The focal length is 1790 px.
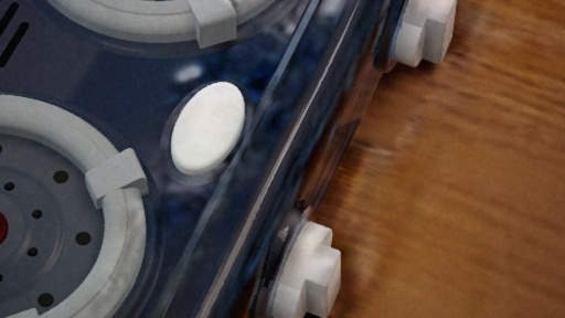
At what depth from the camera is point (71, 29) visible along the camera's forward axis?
494 millimetres

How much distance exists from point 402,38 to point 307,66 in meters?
0.043

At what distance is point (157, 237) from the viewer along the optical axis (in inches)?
18.01

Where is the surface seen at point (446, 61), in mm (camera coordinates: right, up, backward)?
(50, 30, -543)

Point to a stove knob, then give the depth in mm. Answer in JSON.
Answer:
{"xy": [318, 283], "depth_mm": 466}

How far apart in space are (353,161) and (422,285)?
0.147 feet

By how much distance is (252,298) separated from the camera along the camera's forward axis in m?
0.459

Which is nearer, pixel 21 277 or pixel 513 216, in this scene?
pixel 21 277

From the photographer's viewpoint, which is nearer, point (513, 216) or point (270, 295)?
point (270, 295)

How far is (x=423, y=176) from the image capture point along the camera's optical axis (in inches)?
20.48

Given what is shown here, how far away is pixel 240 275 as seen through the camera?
1.489ft

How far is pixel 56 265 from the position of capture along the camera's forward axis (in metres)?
0.451

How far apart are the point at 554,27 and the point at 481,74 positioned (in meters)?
0.030

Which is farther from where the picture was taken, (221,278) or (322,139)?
(322,139)

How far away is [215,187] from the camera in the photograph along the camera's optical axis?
46.8 centimetres

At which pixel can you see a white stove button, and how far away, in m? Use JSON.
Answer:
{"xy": [193, 133], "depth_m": 0.472}

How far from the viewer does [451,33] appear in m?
0.537

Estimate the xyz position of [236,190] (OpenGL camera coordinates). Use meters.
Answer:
(-0.012, -0.008, -0.465)

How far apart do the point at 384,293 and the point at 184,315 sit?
76 millimetres
